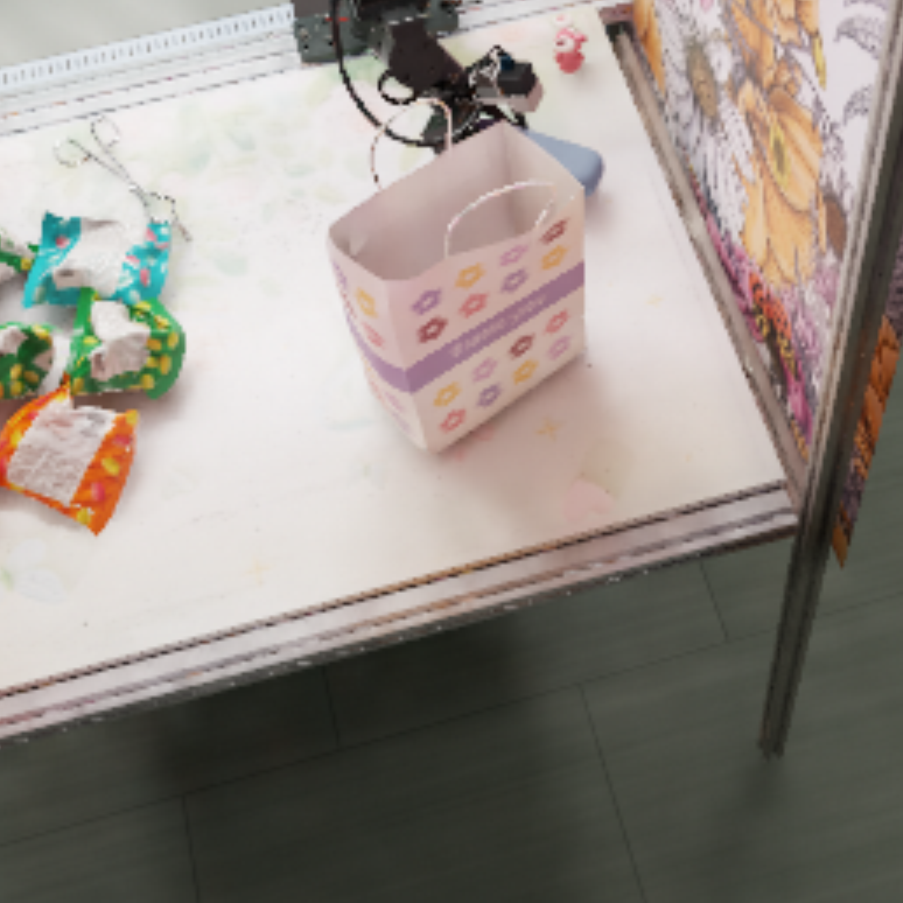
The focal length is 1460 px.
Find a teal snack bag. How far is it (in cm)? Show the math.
Pixel: (71, 253)
Edges: (35, 260), (167, 272)
Size in the image = √((167 - 35)² + (272 - 260)²) = 133 px
Actual size ≈ 15.0 cm
Distance from the camera = focal length · actual size / size in the image = 1460 · 15.0 / 133 = 164.7 cm
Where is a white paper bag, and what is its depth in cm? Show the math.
Pixel: (439, 239)
Edges: (350, 331), (569, 174)
Size in the image = √((569 - 350)² + (331 - 174)²) = 269 px
Actual size ≈ 25.3 cm
Distance from the camera = focal length · actual size / size in the image = 1460 · 25.3 / 269 = 137.3 cm
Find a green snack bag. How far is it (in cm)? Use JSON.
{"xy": [29, 358], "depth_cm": 151.0}
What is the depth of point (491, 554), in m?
1.45
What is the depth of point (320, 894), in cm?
205.3
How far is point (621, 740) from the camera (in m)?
2.15
